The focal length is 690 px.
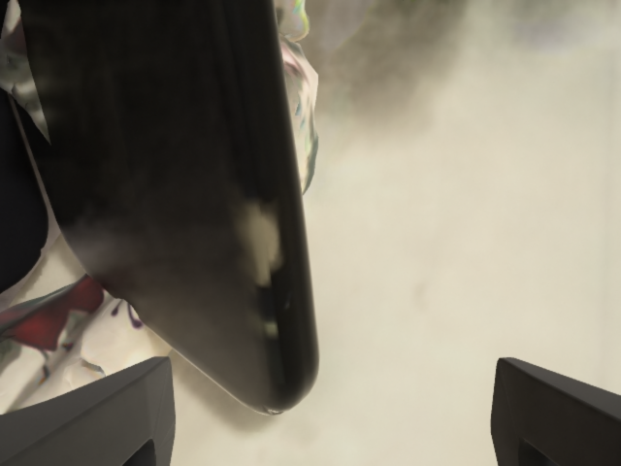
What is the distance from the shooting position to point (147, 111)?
0.586ft

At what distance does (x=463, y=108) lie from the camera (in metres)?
0.278

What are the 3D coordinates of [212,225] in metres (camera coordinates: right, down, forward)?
(-0.025, -0.002, 0.177)

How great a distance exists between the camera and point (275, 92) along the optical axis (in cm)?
15.2

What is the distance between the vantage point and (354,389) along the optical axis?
22.6 centimetres

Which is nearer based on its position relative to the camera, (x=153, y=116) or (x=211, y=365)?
(x=153, y=116)

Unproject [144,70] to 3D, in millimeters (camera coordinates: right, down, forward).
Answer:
(-41, -40, 171)

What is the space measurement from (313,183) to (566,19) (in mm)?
124

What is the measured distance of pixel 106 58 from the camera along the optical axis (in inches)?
7.21

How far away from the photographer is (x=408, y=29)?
1.042 ft

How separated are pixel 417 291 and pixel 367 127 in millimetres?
85

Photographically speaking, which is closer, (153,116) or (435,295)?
(153,116)

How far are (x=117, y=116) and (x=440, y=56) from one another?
6.31 inches

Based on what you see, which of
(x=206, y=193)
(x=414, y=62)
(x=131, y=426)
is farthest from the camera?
(x=414, y=62)

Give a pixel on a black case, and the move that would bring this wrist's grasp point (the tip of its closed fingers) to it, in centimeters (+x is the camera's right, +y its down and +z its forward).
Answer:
[204,227], offset (-3.2, -2.8, 6.6)

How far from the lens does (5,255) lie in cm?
28.2

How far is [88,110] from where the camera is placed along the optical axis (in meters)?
0.205

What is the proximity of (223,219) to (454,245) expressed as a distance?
102 mm
